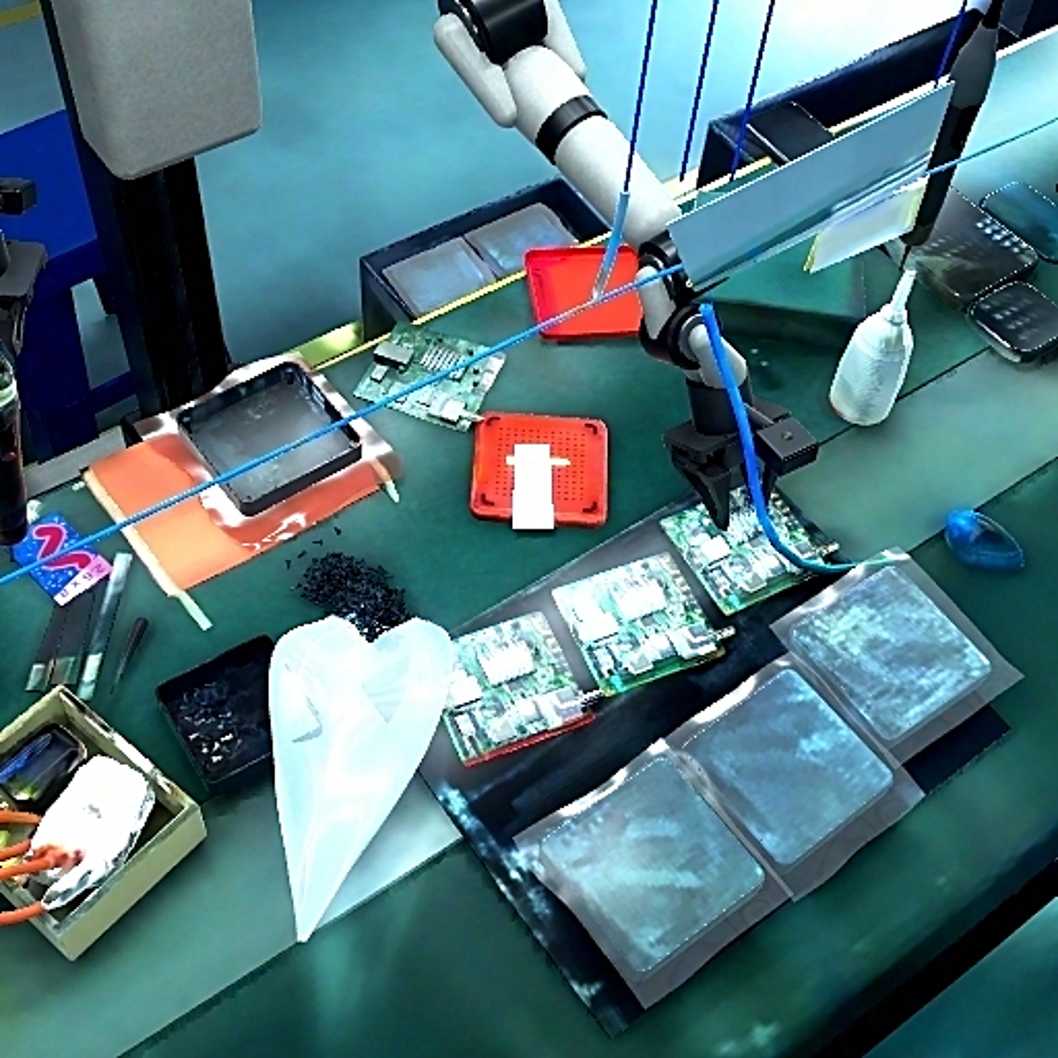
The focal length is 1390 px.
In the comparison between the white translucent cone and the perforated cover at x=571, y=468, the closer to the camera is the white translucent cone.
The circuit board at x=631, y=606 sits 1.24 metres from the camera.
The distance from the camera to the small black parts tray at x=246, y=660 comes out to 1.19 metres.
